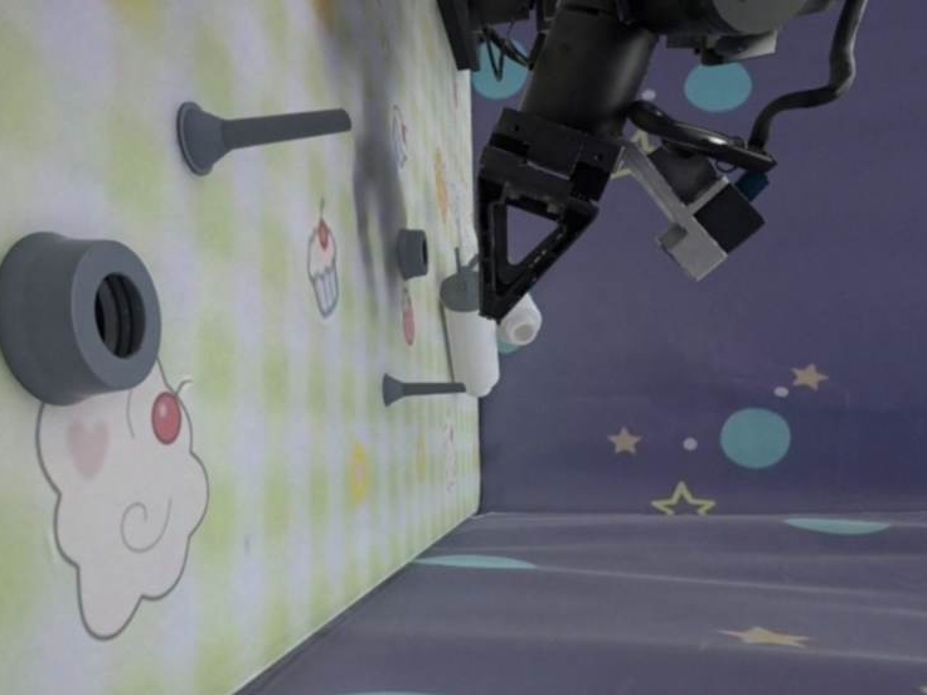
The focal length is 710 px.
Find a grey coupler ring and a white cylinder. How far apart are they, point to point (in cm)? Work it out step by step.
Grey coupler ring: at (43, 309), depth ~ 13.1 cm
White cylinder: at (460, 293), depth ~ 62.6 cm
Offset across the image ~ 15.1 cm
Depth offset = 62.6 - 13.1 = 49.5 cm
Total distance = sqrt(offset across the image**2 + depth offset**2) = sqrt(15.1**2 + 49.5**2) = 51.8 cm
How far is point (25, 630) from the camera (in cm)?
13.7
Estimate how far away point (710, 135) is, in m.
0.350
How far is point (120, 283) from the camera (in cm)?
15.7
